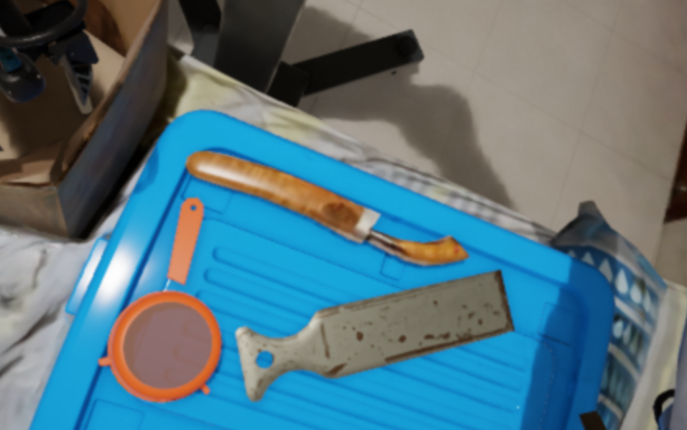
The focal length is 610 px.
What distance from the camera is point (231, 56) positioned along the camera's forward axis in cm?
116.6

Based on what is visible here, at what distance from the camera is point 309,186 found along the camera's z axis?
80.0 centimetres

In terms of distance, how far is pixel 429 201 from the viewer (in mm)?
855

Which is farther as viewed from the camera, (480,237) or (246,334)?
(480,237)

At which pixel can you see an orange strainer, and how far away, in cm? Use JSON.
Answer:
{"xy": [175, 340], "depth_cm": 69.3}

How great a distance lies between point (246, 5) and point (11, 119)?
15.21 inches

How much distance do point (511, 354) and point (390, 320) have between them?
0.626 ft

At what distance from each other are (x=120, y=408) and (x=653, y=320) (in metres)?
0.87

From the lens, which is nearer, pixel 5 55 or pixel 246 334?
pixel 5 55

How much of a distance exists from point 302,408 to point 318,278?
0.17 metres

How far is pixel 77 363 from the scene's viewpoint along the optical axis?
27.70 inches

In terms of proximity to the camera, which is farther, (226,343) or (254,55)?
(254,55)

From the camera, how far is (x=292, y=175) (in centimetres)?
81.3

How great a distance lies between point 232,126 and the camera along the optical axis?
801 millimetres

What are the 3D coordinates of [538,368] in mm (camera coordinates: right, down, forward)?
(279, 220, 866)

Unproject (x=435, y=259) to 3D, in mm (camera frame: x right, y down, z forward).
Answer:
(125, 60, 818)

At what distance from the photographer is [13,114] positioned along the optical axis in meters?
0.85

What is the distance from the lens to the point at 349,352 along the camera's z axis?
2.604ft

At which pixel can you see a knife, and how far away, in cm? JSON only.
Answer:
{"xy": [231, 170], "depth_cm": 78.1}

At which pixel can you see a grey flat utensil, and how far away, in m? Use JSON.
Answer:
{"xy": [455, 313], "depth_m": 0.843}
